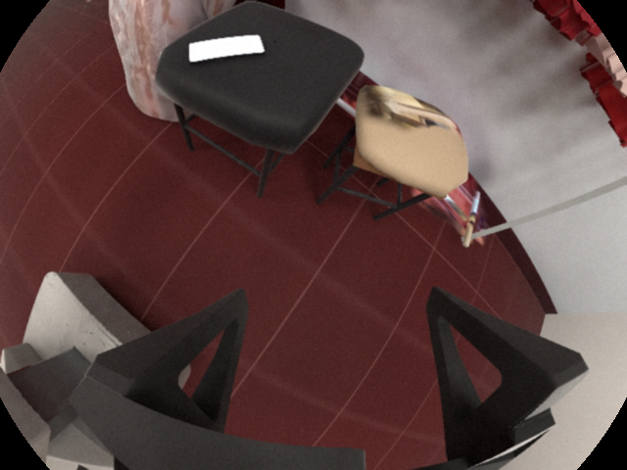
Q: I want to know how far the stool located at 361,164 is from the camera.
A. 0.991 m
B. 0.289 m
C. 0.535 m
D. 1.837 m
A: C
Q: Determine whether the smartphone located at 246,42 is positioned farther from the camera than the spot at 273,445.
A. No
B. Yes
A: B
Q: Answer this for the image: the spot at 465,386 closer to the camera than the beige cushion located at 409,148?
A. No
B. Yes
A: B
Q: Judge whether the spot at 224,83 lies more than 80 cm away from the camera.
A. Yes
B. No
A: B
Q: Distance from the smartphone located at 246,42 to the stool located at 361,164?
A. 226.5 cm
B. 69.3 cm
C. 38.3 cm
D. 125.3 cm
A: C
